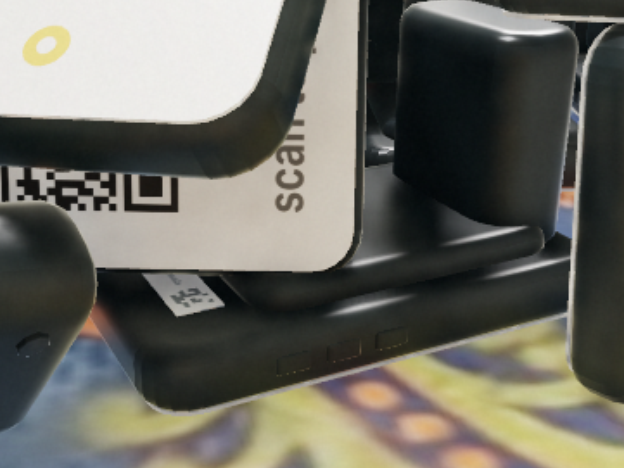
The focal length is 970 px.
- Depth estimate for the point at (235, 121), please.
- 0.177 meters
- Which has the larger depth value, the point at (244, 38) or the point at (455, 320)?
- the point at (455, 320)
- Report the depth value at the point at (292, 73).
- 0.187 meters
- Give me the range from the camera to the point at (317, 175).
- 0.268 meters
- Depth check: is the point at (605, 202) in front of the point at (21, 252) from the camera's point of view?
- no
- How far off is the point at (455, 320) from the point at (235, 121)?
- 0.129 meters
